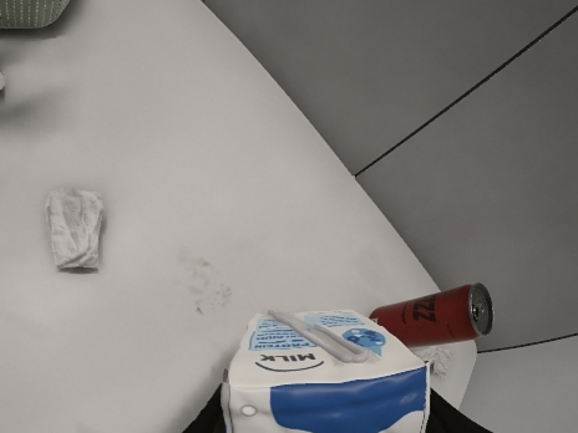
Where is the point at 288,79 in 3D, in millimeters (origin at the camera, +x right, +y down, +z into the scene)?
(-1, -200, 424)

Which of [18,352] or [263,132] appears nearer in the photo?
[18,352]

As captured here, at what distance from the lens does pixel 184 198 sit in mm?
302

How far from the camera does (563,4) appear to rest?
0.16m

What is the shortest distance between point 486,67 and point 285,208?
0.901 feet

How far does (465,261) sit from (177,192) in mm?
395

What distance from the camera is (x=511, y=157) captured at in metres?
0.28

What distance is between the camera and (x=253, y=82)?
416 millimetres

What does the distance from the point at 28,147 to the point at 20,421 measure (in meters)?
0.25

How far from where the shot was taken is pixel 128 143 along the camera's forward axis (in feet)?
0.95

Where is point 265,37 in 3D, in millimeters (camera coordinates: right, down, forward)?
(-33, -262, 406)

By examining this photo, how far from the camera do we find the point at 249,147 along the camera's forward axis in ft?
1.21

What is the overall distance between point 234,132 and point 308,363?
0.32m

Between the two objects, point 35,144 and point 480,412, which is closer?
point 35,144

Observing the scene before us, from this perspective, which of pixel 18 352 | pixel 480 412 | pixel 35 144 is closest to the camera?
pixel 18 352

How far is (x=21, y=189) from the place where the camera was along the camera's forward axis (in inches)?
8.39

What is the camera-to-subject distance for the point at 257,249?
325mm
